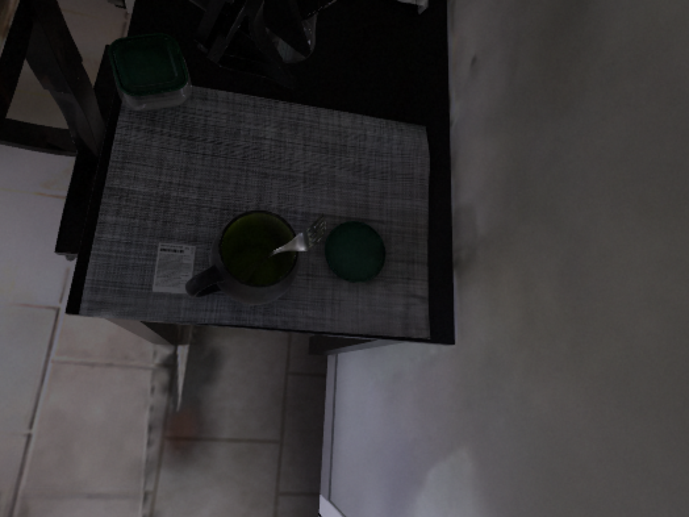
From the viewpoint of this photo, the point at (332, 241) is 63.1 cm away.
As far as I can tell, the dark green disc at (353, 241) is 63.9 cm from the camera.
Looking through the camera, the silver fork at (301, 242) is about 49.7 cm away.
The point at (280, 149) appears at a camera distance of 64.6 cm.
Looking through the camera, the point at (282, 124) is about 65.6 cm away.
From where the picture was taken, the point at (195, 132) is about 61.7 cm away.
